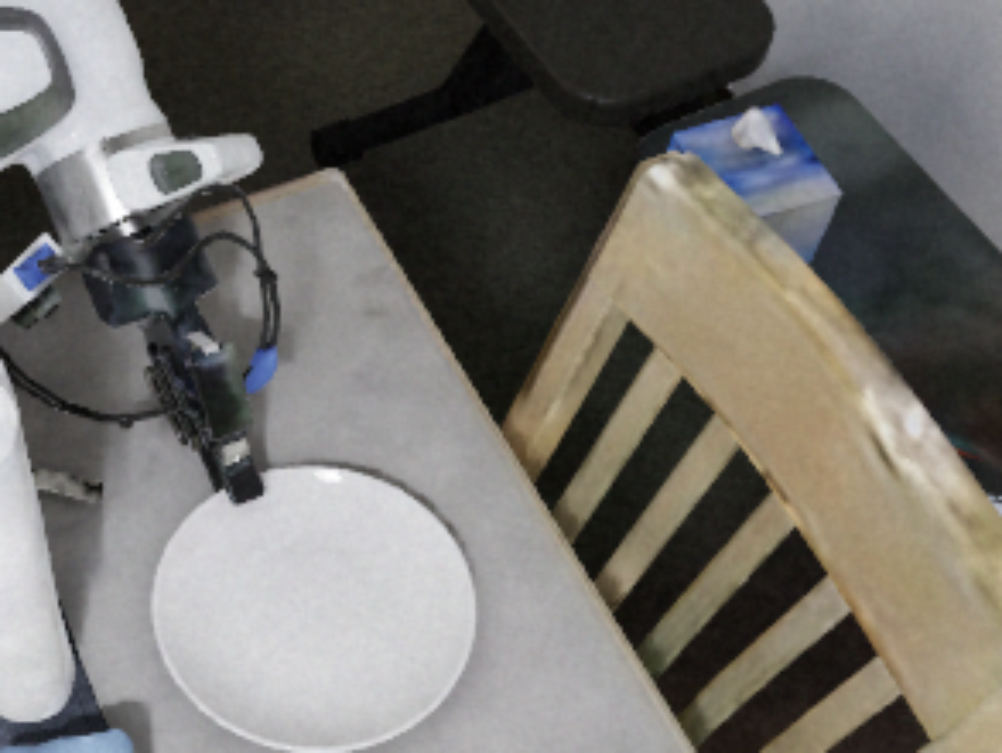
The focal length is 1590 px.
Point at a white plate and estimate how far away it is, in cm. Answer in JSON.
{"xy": [268, 580], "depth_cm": 99.0}
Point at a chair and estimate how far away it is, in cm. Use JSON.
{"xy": [757, 306], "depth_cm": 96.3}
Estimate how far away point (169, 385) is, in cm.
99.2
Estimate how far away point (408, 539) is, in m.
1.00
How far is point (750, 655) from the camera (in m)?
1.05
